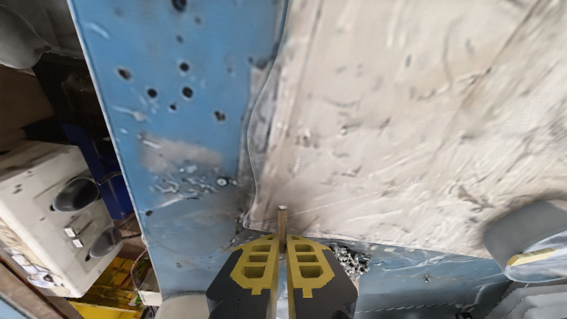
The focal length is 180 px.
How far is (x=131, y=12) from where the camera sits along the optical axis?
68mm

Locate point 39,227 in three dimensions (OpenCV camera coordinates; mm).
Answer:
(-277, 77, 204)

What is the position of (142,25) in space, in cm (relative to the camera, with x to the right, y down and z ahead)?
(-5.5, -5.2, 7.0)

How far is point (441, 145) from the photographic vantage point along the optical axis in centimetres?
9.0

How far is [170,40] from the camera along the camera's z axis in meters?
0.073

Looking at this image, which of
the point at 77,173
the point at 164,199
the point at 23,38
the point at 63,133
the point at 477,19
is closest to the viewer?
the point at 477,19

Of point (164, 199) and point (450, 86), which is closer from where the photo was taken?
point (450, 86)

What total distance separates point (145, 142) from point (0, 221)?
0.235m

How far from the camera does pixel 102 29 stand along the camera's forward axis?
71mm

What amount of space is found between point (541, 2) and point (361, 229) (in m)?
0.124

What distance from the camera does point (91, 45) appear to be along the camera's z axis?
0.241 feet

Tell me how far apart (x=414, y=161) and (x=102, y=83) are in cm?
15.5

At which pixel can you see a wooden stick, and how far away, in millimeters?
[281, 220], 110 millimeters

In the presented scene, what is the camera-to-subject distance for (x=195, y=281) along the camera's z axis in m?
0.176

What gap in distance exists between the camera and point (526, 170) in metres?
0.098

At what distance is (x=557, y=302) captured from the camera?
15.0cm

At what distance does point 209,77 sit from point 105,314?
55.06 inches

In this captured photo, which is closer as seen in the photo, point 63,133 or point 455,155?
point 455,155
